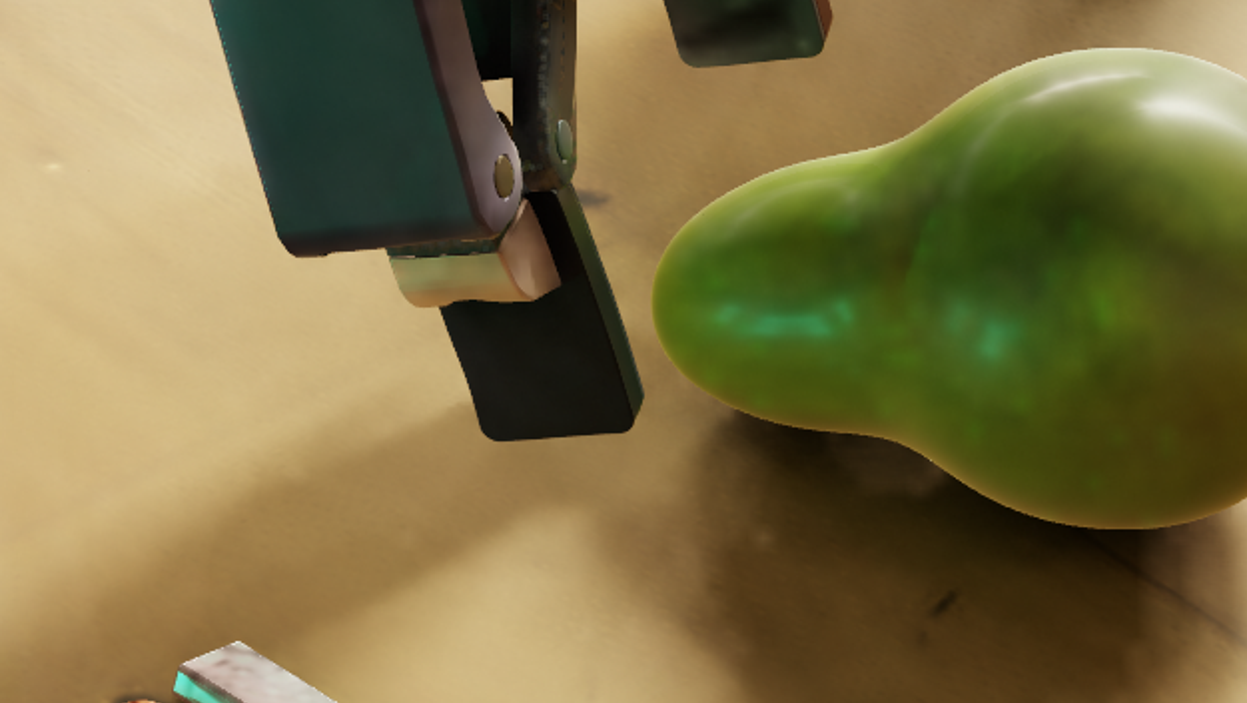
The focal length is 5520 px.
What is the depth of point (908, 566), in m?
0.73
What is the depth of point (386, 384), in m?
0.76
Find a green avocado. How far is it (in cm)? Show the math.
Pixel: (1148, 356)
Endpoints: (948, 473), (1101, 48)
Apparent span = √((1101 − 948)² + (473 − 48)²) = 452 px
Physical span ≈ 5.9 cm
Distance from the camera = focal length × physical span ÷ apparent span = 5520 × 5.9 ÷ 452 = 72.1 cm
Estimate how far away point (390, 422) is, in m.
0.75
